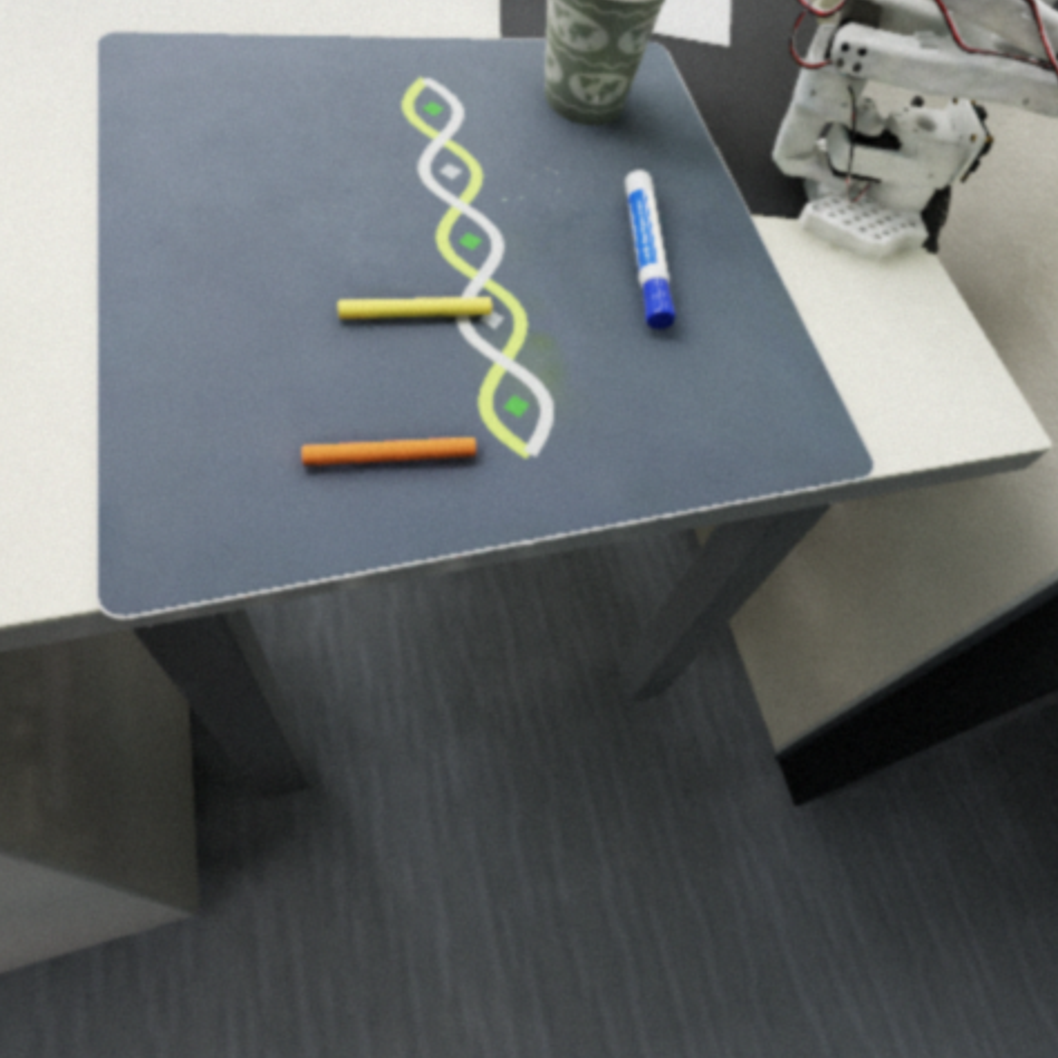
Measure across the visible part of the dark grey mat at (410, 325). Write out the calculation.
Real span ≈ 38.6 cm
Endpoints: (96, 325), (805, 325)
Apparent span = 805 - 96 = 709 px
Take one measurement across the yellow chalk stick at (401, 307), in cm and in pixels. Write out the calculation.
Real span ≈ 7.9 cm
Endpoints: (339, 309), (490, 306)
Apparent span = sqrt((490 - 339)^2 + (309 - 306)^2) = 151 px
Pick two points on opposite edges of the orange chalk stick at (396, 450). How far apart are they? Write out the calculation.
Real span ≈ 8.0 cm
Endpoints: (301, 455), (475, 447)
Apparent span = sqrt((475 - 301)^2 + (455 - 447)^2) = 174 px
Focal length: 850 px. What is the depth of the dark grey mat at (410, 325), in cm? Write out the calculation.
Depth = focal length * real span / apparent span = 850 * 38.6 / 709 = 46.3 cm
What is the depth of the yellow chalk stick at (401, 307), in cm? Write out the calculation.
Depth = focal length * real span / apparent span = 850 * 7.9 / 151 = 44.5 cm
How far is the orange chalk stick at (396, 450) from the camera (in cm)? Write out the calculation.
Depth = focal length * real span / apparent span = 850 * 8.0 / 174 = 39.1 cm
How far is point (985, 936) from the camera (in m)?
1.070
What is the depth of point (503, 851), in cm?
100.1
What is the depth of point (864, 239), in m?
0.562
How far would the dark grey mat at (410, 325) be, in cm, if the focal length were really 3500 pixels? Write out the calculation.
Depth = focal length * real span / apparent span = 3500 * 38.6 / 709 = 190.6 cm
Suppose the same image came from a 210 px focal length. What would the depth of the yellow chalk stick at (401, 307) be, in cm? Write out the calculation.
Depth = focal length * real span / apparent span = 210 * 7.9 / 151 = 11.0 cm
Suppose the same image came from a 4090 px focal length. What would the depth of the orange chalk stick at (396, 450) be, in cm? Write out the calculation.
Depth = focal length * real span / apparent span = 4090 * 8.0 / 174 = 188.0 cm
